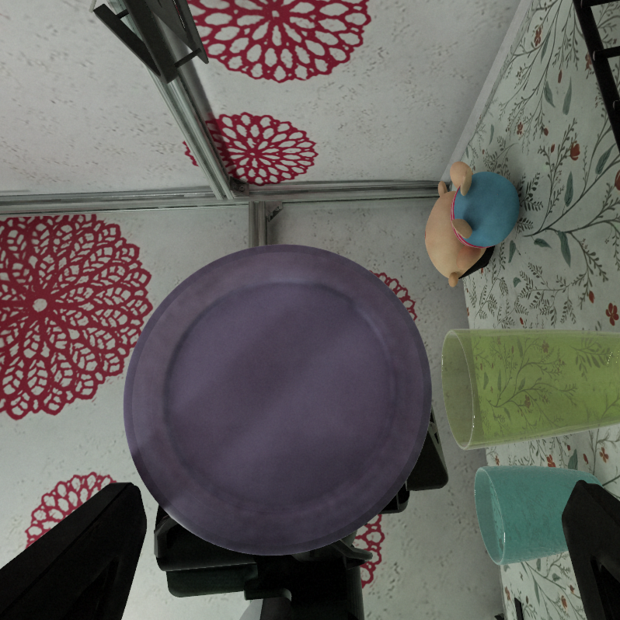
The camera sees the doll seen at [455, 249] at a depth of 580 mm.
The estimated width of the doll seen at [455, 249] is 145 mm.
The vector from the tall green clear cup seen at [606, 383] to the doll seen at [455, 249] has a length of 310 mm.
